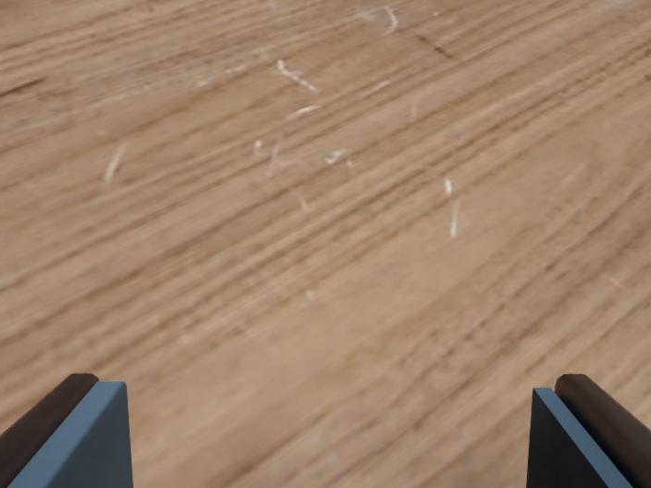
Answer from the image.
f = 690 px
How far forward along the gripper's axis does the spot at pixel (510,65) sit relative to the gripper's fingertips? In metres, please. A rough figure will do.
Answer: 0.19 m more.
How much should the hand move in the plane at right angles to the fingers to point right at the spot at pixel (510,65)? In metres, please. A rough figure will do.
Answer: Slide 0.07 m right and 0.06 m up.
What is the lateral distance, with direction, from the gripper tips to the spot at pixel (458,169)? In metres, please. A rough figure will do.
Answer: It comes to 0.04 m right.
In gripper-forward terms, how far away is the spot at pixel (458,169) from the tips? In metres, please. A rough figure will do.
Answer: The spot at pixel (458,169): 0.14 m.
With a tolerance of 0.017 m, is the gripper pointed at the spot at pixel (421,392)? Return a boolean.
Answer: false
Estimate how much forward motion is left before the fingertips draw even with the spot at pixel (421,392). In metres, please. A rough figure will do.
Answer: Looks like 0.07 m.
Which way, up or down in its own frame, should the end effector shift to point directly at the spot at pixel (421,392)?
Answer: Go down.
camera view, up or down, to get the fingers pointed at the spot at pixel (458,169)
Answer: Go up.
